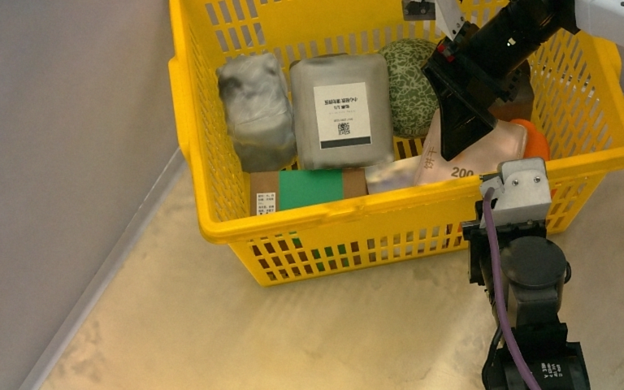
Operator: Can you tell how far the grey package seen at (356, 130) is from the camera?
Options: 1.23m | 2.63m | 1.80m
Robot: 1.23m
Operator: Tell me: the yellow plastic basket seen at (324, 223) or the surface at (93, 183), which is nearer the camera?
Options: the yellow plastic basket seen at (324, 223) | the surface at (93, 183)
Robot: the yellow plastic basket seen at (324, 223)
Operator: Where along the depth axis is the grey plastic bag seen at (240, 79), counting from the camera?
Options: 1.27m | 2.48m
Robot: 1.27m
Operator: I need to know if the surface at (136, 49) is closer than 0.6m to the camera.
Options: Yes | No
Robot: No
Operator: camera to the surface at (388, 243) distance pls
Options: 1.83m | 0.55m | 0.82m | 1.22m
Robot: 1.22m
